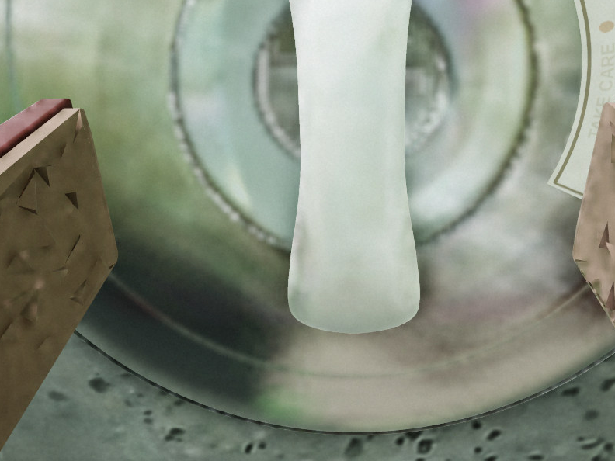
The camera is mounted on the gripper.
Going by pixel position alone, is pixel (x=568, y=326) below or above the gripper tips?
Below

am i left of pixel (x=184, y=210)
No

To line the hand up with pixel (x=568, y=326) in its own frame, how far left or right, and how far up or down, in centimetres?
Right: 7.4 cm, then down: 9.4 cm

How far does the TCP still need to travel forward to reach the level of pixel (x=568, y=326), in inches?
About 3.1 in

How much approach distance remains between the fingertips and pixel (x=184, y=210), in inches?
About 2.9 in

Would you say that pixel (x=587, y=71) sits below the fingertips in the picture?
No

